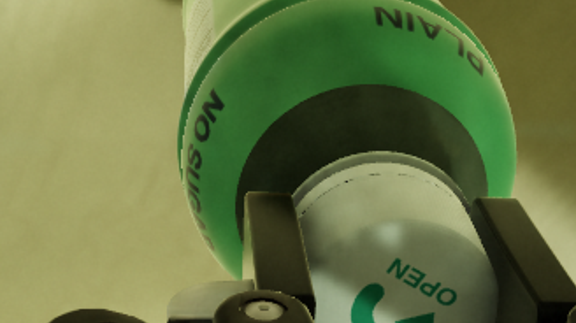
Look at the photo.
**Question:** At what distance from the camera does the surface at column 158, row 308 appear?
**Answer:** 422 mm.

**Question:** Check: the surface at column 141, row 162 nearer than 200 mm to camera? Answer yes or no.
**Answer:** No.

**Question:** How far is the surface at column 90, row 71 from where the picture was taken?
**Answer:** 384 mm.

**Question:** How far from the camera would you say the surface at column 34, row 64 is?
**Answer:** 382 mm.

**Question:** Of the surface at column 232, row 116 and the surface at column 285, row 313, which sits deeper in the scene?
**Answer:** The surface at column 232, row 116.

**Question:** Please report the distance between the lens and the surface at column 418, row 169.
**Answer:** 167 mm.

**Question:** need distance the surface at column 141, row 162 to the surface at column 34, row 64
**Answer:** 54 mm.

